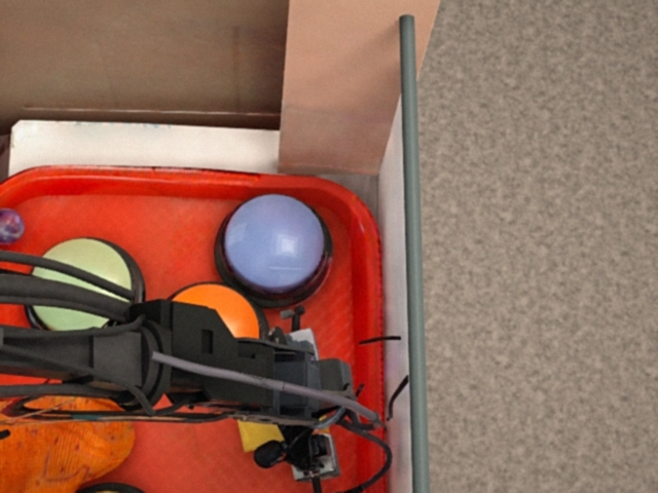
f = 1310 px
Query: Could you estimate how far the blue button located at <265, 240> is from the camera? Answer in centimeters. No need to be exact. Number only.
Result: 93
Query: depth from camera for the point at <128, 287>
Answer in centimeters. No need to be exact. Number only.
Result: 93
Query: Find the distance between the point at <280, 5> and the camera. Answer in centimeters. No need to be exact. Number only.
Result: 85
